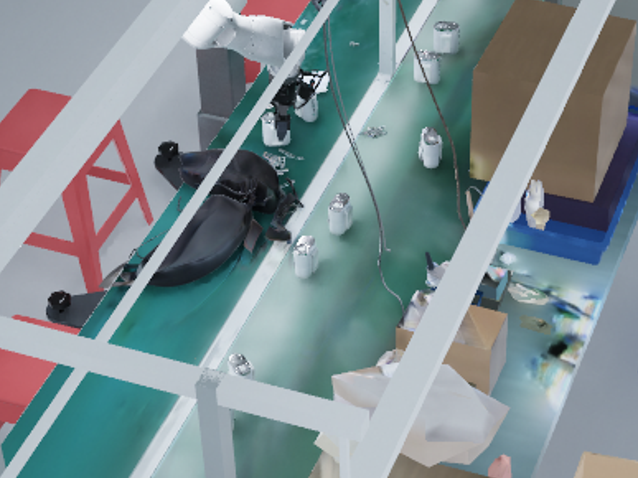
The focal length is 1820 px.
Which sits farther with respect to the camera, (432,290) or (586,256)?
(586,256)

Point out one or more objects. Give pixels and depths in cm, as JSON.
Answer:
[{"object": "blue plastic crate", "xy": [594, 224], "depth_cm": 436.3}]

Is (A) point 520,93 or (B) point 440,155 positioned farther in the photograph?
(B) point 440,155

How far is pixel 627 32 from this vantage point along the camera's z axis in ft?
14.143

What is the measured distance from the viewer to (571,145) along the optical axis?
4244 millimetres

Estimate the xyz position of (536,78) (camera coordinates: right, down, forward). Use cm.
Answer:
(50.0, -37.0, 418.3)

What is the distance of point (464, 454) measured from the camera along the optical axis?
3.587 m

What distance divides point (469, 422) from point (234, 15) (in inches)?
48.21

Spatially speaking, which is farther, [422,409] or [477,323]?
[477,323]

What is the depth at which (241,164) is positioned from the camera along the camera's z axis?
450.5 cm

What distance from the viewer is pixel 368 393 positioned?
360.0 centimetres

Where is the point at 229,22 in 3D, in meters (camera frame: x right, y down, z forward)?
(-0.203, -0.495, 4.202)

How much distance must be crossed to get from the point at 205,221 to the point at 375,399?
0.906m

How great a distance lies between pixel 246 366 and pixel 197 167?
74.6cm

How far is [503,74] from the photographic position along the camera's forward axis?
13.766 ft

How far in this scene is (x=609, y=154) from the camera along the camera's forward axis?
439.2 cm

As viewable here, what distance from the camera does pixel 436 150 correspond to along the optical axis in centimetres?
454.5

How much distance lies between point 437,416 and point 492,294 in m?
0.674
